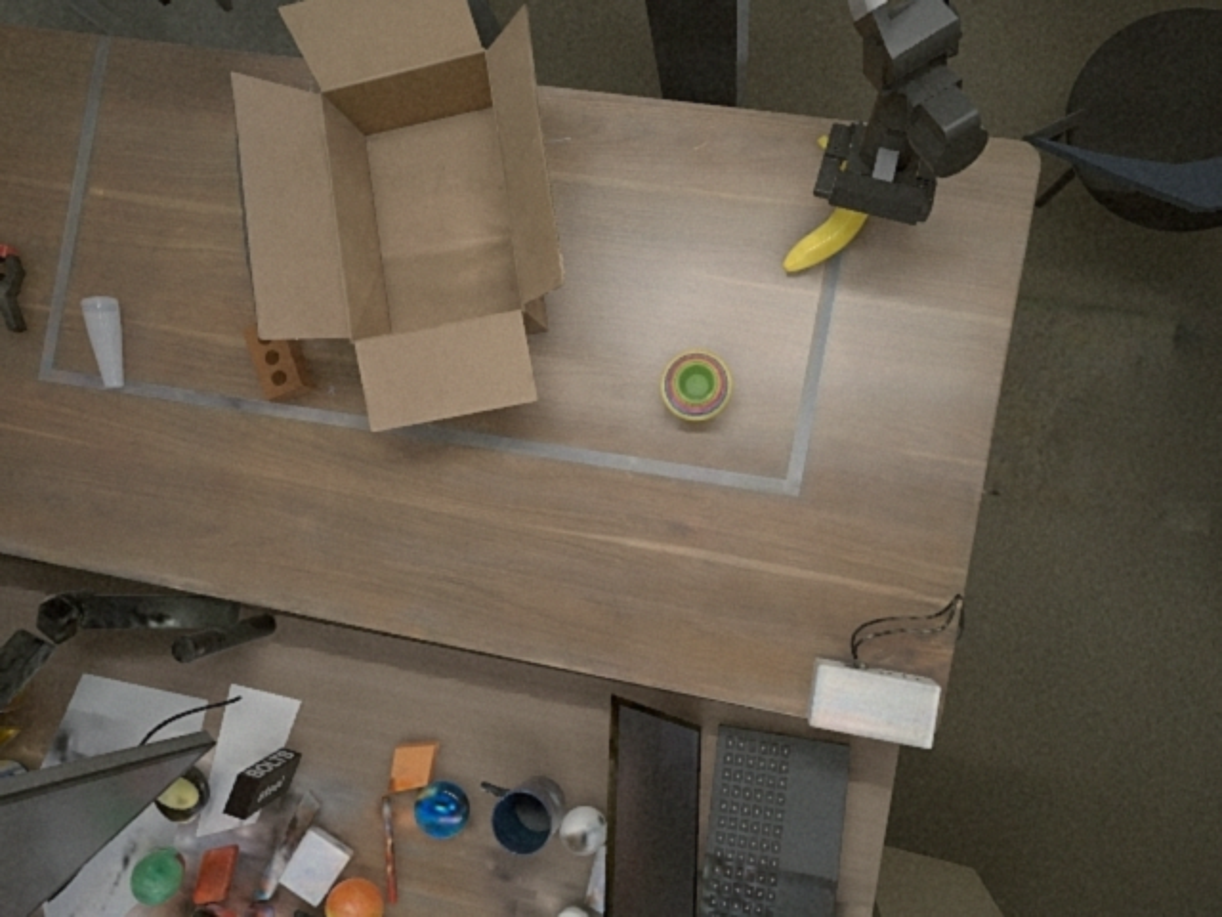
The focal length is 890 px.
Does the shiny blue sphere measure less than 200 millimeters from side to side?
yes
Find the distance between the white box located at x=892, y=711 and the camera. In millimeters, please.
1021
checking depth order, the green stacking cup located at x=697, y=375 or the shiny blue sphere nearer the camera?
green stacking cup
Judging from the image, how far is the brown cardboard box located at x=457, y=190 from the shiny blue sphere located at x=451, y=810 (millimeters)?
866
